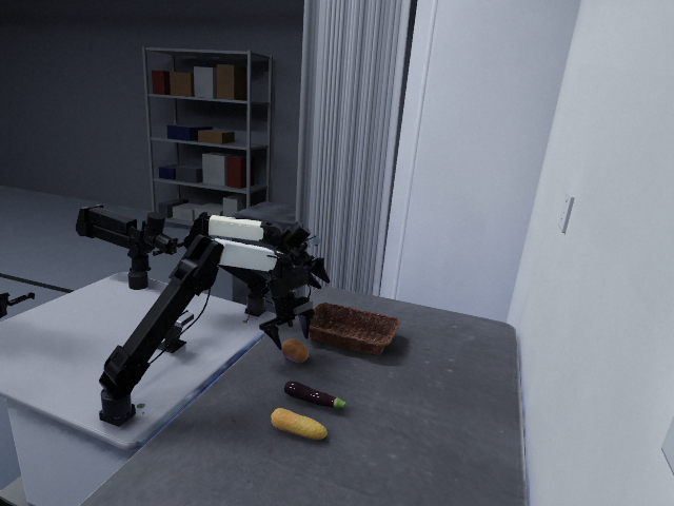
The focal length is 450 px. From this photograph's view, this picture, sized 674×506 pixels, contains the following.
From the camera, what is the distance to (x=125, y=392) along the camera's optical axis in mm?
986

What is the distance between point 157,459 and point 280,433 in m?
0.260

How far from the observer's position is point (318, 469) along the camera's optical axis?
92.4 centimetres

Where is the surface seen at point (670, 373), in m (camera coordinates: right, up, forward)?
(0.307, -0.111, 0.411)

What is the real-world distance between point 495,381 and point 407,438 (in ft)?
1.270

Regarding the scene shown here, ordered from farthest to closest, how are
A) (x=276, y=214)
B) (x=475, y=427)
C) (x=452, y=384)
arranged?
(x=276, y=214)
(x=452, y=384)
(x=475, y=427)

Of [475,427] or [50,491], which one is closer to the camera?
[475,427]

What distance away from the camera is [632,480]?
1.463 ft

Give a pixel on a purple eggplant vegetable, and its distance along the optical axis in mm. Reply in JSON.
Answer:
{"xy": [322, 400], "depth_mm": 1097}

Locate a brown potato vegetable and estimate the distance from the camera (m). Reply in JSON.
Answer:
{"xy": [296, 352], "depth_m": 1.267}

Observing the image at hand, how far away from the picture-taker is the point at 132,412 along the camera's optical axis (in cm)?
103.1

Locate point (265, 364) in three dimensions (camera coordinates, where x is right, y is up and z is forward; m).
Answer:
(-0.203, -0.318, 1.279)

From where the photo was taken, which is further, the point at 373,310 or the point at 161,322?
the point at 373,310

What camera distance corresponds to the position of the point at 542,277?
4.279 feet

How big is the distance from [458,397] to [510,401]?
139 millimetres

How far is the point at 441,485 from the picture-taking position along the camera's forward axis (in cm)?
90.7

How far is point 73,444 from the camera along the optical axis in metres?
1.286

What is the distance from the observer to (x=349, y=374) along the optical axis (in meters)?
1.258

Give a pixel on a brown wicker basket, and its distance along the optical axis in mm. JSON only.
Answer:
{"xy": [372, 342], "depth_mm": 1319}

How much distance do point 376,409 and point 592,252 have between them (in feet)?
2.045

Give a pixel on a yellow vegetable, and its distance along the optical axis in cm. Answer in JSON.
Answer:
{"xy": [280, 414], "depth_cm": 101.5}
